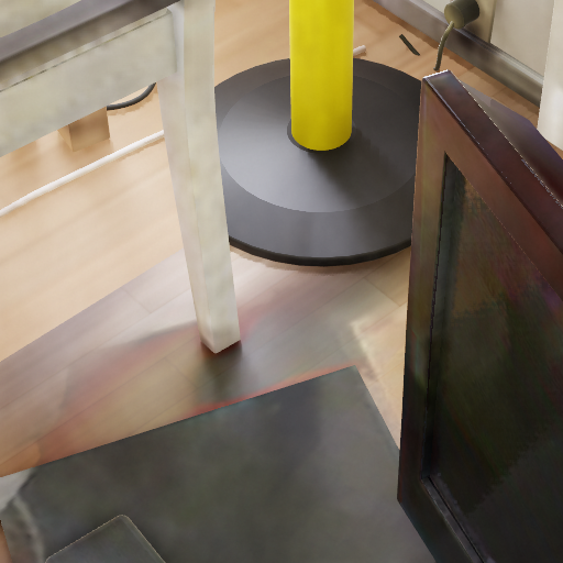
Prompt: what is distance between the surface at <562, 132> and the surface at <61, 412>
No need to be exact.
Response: roughly 0.7 m

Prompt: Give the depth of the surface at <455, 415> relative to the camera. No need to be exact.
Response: roughly 1.3 m

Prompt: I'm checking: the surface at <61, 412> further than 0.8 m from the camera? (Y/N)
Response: Y

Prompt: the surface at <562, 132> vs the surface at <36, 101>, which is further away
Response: the surface at <562, 132>

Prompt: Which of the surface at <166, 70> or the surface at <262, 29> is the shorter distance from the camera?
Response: the surface at <166, 70>

